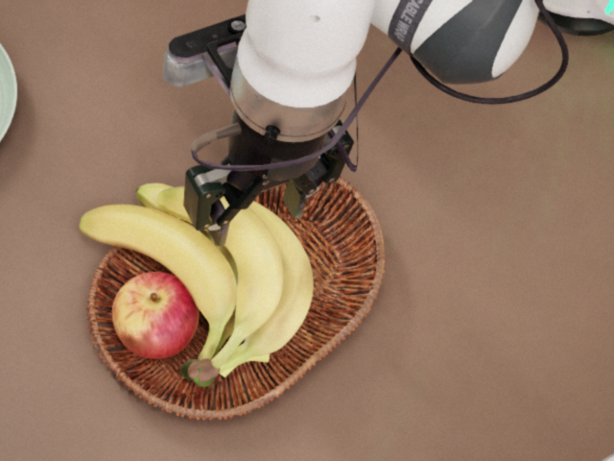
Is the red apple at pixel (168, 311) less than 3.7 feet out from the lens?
No

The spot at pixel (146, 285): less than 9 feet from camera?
Yes

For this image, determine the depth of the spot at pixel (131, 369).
~5 feet

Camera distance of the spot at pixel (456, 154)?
~5 feet

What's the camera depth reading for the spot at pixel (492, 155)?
~5 feet

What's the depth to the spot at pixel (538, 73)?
~6 feet

